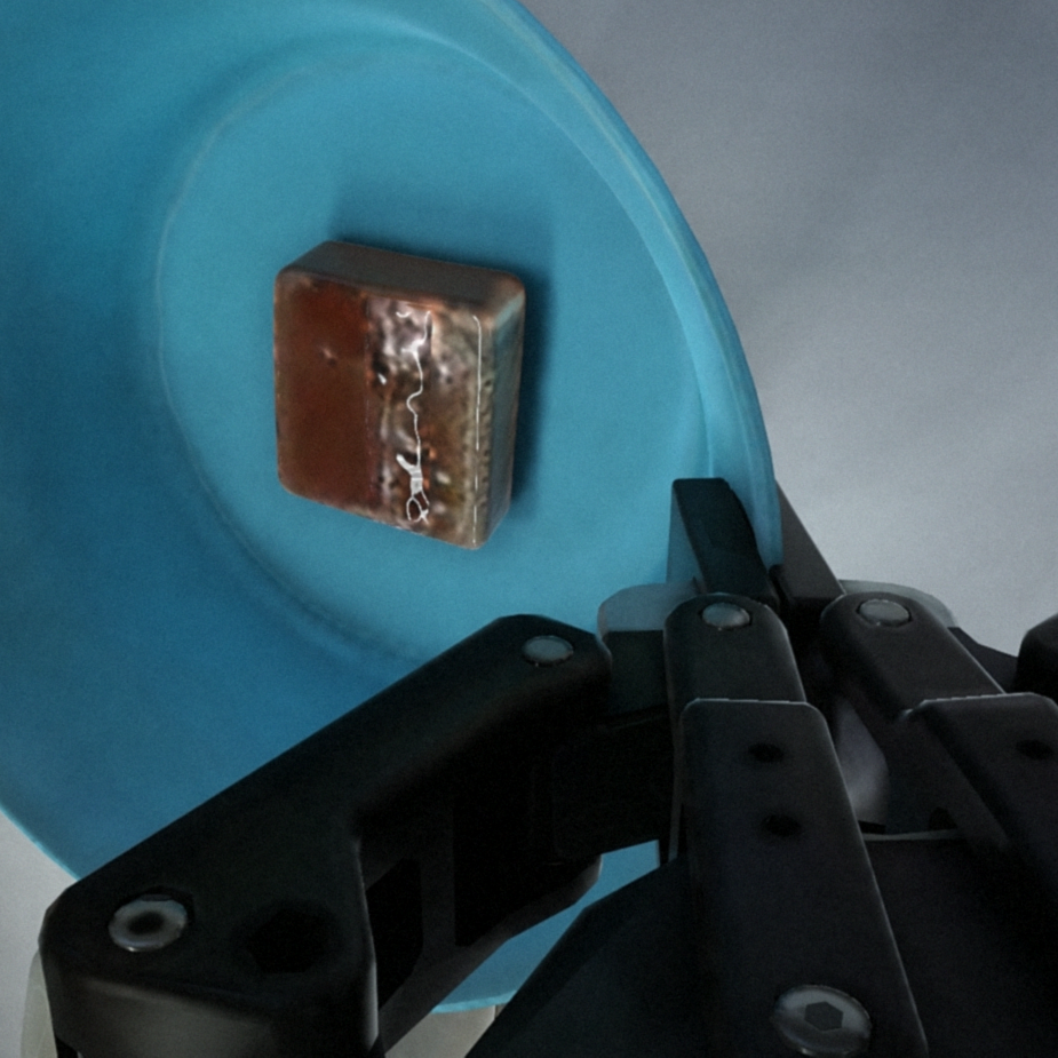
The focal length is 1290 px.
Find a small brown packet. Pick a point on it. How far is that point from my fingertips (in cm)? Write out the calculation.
Where the fingertips would meet: at (717, 544), depth: about 17.4 cm
Small brown packet: at (400, 408), depth: about 21.8 cm
Ahead = object depth - fingertip depth = 21.8 - 17.4 = 4.4 cm
Right of the fingertips: about -4.6 cm
Down from the fingertips: about -2.2 cm
Distance = sqrt(ahead^2 + right^2 + down^2) = sqrt(4.4^2 + (-4.6)^2 + (-2.2)^2) = 6.7 cm
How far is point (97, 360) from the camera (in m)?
0.256
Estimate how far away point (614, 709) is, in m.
0.123
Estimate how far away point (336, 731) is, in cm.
10.9
